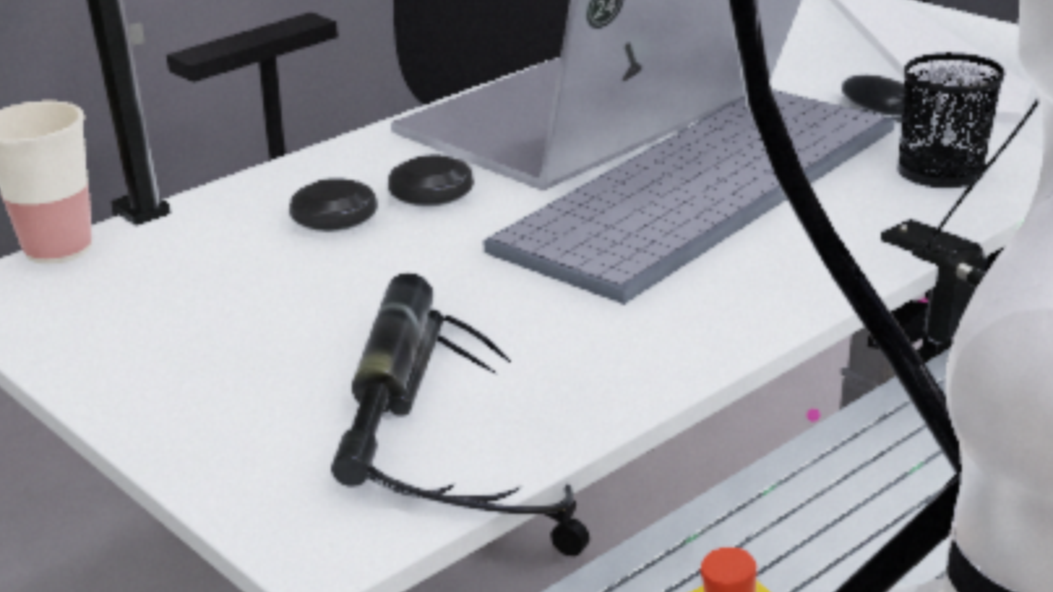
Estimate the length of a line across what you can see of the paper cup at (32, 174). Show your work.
Physical size: about 14.2 cm
Edges: (27, 101), (40, 262)
Apparent size = sqrt((40 - 27)^2 + (262 - 101)^2) = 162 px
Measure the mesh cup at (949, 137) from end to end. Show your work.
Physical size: about 12.8 cm
Edges: (945, 187), (956, 52)
Apparent size = sqrt((956 - 945)^2 + (187 - 52)^2) = 135 px
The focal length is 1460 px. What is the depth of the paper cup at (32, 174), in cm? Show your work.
Distance = focal length * physical size / apparent size = 1460 * 14.2 / 162 = 128.0 cm
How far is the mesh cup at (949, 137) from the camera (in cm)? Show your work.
Distance = focal length * physical size / apparent size = 1460 * 12.8 / 135 = 138.4 cm
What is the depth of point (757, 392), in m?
2.590
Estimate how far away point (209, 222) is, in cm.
135.0
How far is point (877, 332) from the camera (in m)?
0.883
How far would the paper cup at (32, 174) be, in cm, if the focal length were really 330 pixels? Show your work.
Distance = focal length * physical size / apparent size = 330 * 14.2 / 162 = 28.9 cm
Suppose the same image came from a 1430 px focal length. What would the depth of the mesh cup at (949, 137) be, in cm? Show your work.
Distance = focal length * physical size / apparent size = 1430 * 12.8 / 135 = 135.6 cm
